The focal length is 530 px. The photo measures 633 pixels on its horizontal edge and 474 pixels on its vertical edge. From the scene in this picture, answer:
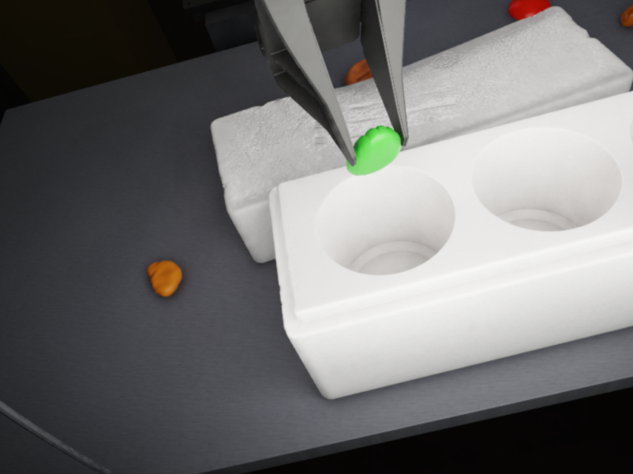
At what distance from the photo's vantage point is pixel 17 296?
23.17 inches

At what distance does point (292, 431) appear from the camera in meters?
0.430

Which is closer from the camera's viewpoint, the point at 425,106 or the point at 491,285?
the point at 491,285

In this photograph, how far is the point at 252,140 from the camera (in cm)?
53.4

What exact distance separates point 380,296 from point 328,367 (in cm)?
8.0

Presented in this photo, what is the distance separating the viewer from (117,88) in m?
0.801

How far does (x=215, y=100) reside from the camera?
0.730 m

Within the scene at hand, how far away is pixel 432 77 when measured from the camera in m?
0.544

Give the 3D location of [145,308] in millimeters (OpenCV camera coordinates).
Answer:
(-171, 72, 540)

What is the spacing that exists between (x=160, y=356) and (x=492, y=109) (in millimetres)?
385

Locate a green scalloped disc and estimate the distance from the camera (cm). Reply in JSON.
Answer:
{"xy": [385, 145], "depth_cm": 30.6}

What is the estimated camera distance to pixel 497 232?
0.349 metres

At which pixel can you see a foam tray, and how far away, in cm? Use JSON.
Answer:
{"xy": [526, 227], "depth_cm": 46.5}

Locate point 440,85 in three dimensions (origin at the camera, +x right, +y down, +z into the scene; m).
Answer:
(0.125, -0.152, 0.530)

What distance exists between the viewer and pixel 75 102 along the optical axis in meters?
0.803

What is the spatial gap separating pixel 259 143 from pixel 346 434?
0.285m

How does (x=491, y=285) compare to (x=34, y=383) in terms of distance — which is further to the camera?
(x=34, y=383)

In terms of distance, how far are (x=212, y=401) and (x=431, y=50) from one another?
0.511m

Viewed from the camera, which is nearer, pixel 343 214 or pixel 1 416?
pixel 343 214
